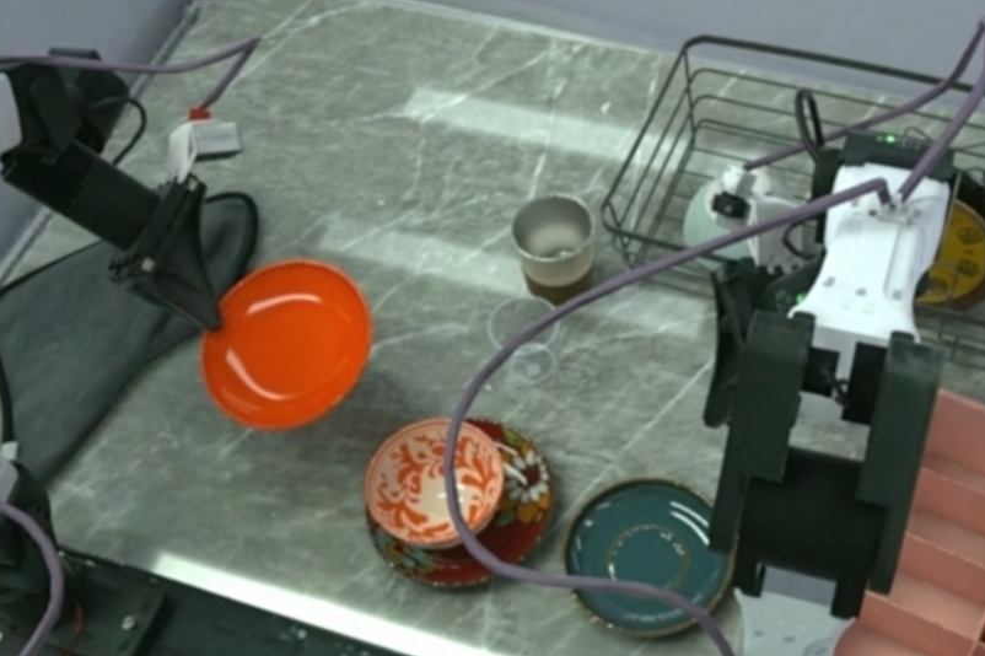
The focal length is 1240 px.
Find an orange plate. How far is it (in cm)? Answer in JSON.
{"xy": [272, 354], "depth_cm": 105.1}
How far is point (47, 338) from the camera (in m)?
1.17
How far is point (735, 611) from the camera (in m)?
1.00
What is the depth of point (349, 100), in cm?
133.2
